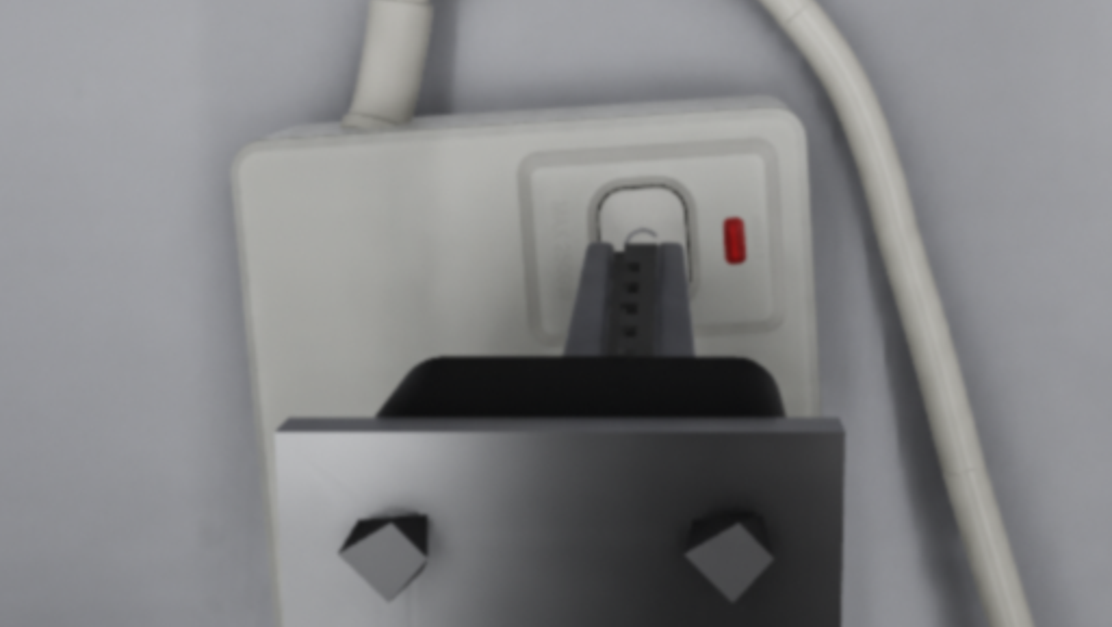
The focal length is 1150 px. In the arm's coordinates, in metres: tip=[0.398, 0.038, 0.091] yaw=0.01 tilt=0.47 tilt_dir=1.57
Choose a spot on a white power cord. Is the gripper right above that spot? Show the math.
White power cord: pixel (915, 300)
Spot straight below the gripper: (641, 288)
Error right in the image ≈ 0.045 m
Error up in the image ≈ -0.005 m
Image right, in the arm's axes = (cos(yaw), sin(yaw)) = (cos(0.01), sin(0.01)) = (1.000, 0.010)
Image up, in the arm's axes = (-sin(yaw), cos(yaw)) = (-0.010, 1.000)
Move = error right · image right + error up · image up = 0.045 · (1.000, 0.010) + (-0.005) · (-0.010, 1.000) = (0.045, -0.005) m
Target = tip + move = (0.398, 0.038) + (0.045, -0.005) = (0.443, 0.033) m
Distance to move = √(0.045² + (-0.005)²) = 0.045 m
Lined up (within 0.02 m)? 0.045 ≥ 0.02, so no
